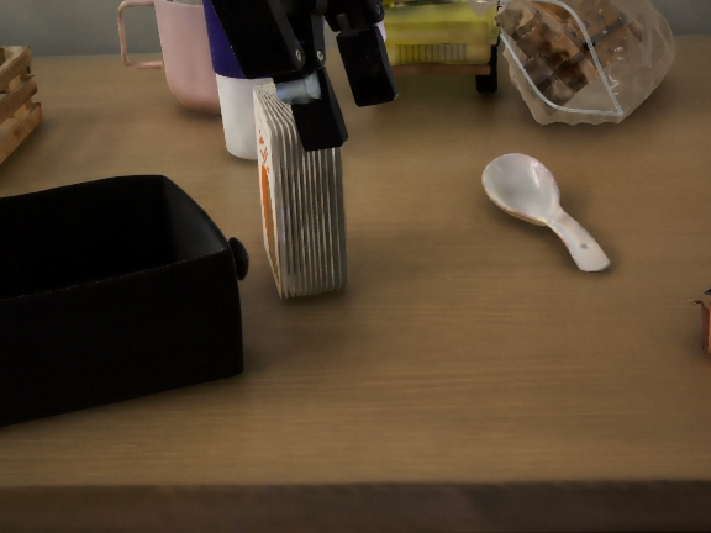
How far back from the lens is the white spoon located at (507, 188)?
(A) 269.1 centimetres
(B) 165.5 centimetres
(C) 101.8 centimetres
Answer: C
What's the 3D distance the black box located at (43, 259) to the white spoon located at (507, 188)?
(A) 20.3 centimetres
(B) 44.2 centimetres
(C) 30.0 centimetres
Answer: C
What's the z-distance of the black box located at (43, 259) from the camera?
(A) 89.4 centimetres
(B) 183.2 centimetres
(C) 43.6 centimetres
(D) 21.3 centimetres
Answer: A
